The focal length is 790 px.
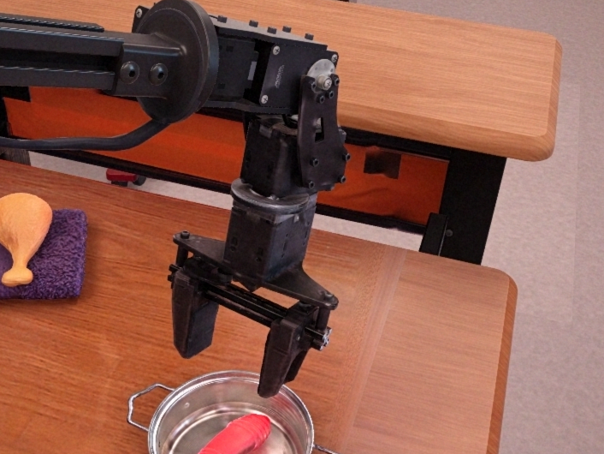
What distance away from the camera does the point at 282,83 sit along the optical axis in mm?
360

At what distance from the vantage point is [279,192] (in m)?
0.390

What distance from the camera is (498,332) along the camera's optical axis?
0.604 m

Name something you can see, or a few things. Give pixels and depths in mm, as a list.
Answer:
- spoon (240,435): 481 mm

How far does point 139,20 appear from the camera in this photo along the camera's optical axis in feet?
1.143

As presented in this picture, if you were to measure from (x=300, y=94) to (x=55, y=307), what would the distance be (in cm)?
32.5

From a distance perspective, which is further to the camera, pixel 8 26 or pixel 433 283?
pixel 433 283

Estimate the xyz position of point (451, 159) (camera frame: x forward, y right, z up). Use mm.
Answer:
(721, 136, 61)

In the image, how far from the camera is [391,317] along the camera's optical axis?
2.006ft

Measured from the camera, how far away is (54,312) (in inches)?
23.48

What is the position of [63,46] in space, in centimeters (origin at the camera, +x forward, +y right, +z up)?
(27.9, -8.4, 6.4)

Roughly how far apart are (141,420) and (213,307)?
120 mm

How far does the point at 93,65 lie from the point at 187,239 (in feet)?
0.504

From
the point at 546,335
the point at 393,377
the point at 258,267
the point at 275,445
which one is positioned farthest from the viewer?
the point at 546,335

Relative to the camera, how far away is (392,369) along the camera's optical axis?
1.863 feet

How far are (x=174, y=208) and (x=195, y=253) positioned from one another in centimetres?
29.0

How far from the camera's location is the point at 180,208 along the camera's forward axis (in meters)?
0.710

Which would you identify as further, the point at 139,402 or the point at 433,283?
the point at 433,283
